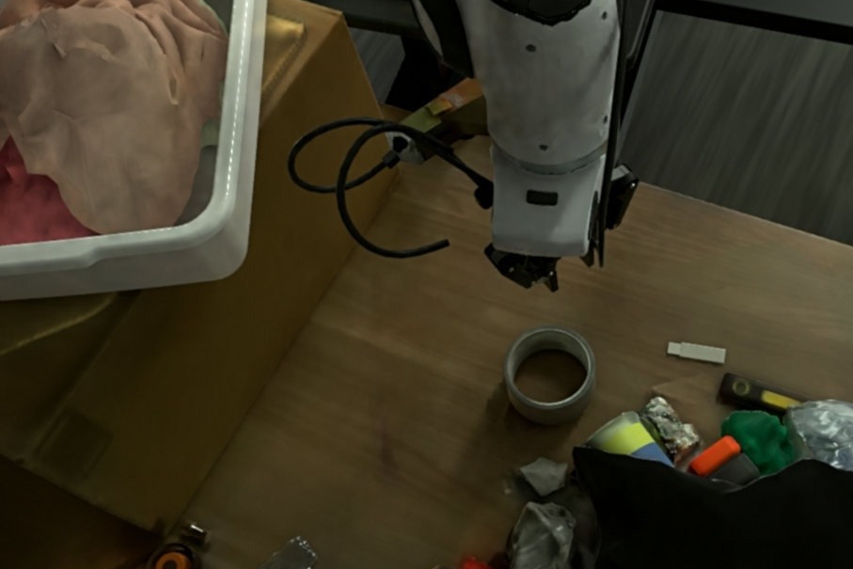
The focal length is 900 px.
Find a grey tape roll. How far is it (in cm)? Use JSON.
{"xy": [541, 340], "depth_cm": 90.0}
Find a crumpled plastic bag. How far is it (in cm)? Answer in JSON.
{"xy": [544, 535], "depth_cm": 79.5}
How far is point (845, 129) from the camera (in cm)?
180.9
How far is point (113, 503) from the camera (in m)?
0.774
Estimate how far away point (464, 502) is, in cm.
86.3
